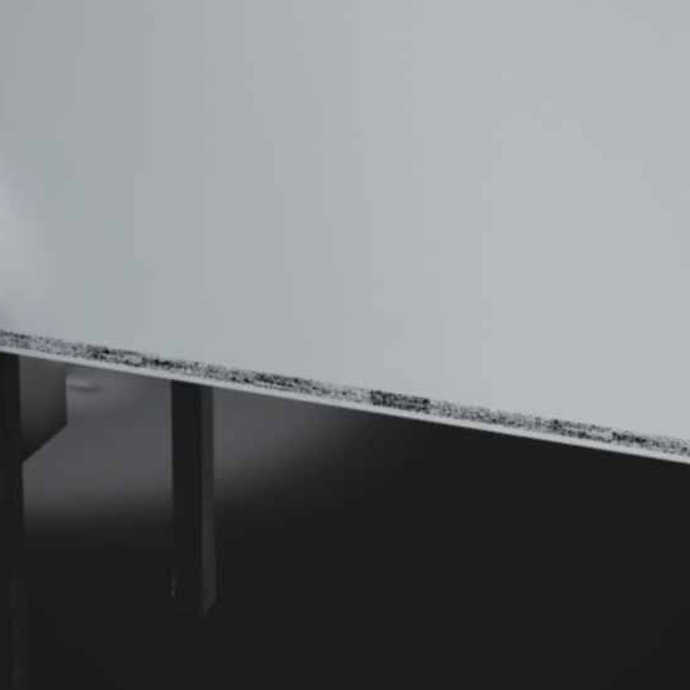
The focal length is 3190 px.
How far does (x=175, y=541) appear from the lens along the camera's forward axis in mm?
4893

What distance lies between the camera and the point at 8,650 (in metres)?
4.276

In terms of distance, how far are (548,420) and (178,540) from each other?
121.4 centimetres

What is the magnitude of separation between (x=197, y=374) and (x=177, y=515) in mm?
946

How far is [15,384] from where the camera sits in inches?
163.82

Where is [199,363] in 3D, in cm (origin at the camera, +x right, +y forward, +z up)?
(-18.0, 395.1, -2.3)

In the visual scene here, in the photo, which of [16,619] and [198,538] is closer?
[16,619]

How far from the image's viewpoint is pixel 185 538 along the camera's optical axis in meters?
4.885

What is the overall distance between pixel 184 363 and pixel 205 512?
94.3cm

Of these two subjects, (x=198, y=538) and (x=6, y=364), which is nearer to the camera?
(x=6, y=364)

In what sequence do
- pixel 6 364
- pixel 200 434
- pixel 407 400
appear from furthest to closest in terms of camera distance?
pixel 200 434 > pixel 6 364 > pixel 407 400

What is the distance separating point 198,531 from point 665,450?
50.15 inches

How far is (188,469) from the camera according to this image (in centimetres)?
483.8

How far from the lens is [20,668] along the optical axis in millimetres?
4308

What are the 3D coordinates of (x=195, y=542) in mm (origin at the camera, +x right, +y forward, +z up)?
(-229, 4880, -303)

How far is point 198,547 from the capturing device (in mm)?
4882

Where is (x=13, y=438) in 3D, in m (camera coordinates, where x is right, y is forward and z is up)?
(-0.435, 4.178, -0.122)

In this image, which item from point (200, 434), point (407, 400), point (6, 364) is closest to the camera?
point (407, 400)

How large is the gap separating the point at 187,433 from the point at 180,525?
0.157 metres

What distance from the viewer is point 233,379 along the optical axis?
3942 mm

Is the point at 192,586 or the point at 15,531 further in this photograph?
the point at 192,586

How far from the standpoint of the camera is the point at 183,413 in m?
4.805

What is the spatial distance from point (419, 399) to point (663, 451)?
307mm
